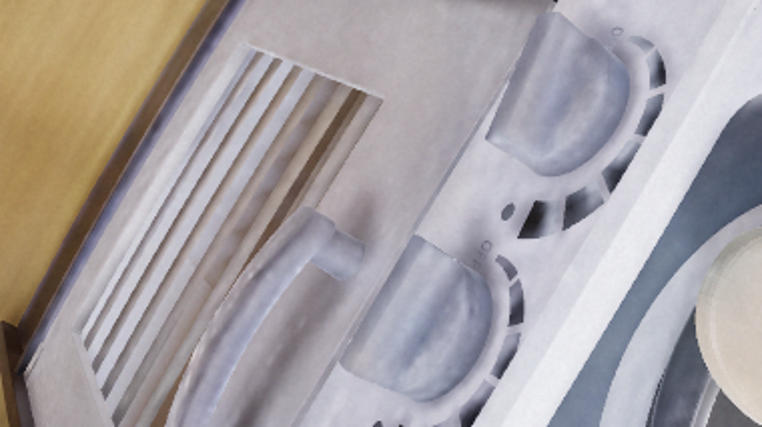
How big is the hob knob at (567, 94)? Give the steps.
Real size ≈ 3.9 cm
Edge pixels: (533, 172), (592, 38)
Size in the image = √((592 - 533)² + (172 - 38)²) = 146 px
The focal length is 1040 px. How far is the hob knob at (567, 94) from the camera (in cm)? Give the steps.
Depth = focal length · real size / size in the image = 1040 · 3.9 / 146 = 27.8 cm
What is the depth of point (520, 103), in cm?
26.1
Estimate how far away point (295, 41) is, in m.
0.49
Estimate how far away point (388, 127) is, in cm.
36.8
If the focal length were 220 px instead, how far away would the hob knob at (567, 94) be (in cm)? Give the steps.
Depth = focal length · real size / size in the image = 220 · 3.9 / 146 = 5.9 cm
